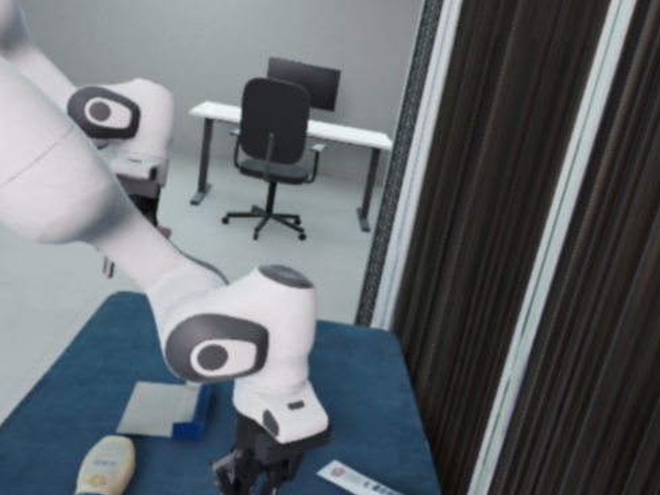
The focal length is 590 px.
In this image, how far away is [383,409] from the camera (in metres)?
1.194

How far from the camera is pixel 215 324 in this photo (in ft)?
2.107

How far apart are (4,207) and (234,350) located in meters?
0.258

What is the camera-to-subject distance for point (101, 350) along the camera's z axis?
1.240 m

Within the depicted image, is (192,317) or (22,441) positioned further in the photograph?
(22,441)

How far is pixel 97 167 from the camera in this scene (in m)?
0.565

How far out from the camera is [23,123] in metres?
0.515

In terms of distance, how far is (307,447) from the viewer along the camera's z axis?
2.329 ft

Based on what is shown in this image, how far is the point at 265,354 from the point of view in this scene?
0.675 m

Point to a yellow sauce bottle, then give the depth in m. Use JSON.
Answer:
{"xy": [111, 463], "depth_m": 0.875}

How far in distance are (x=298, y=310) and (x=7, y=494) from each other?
1.710 feet

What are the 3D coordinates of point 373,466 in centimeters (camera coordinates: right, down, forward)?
(7.5, 37.8, 102.4)

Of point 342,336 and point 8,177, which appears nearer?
point 8,177

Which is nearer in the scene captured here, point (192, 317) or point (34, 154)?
point (34, 154)

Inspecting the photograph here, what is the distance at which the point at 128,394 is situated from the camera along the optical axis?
43.77 inches

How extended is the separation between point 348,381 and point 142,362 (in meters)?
0.424

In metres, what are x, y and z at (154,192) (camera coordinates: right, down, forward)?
(-0.289, -0.092, 1.004)

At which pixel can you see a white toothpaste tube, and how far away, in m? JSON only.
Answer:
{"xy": [377, 490], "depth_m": 0.935}

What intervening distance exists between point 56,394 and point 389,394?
633 millimetres
